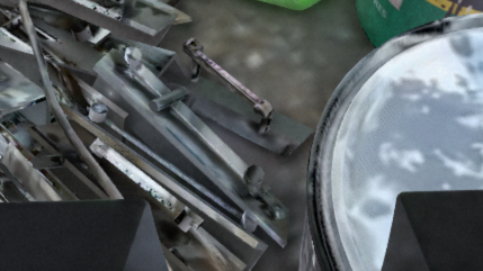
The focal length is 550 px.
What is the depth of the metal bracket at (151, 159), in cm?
36.0
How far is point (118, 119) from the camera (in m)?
0.38
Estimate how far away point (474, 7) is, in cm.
35.7
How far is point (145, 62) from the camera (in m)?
0.39
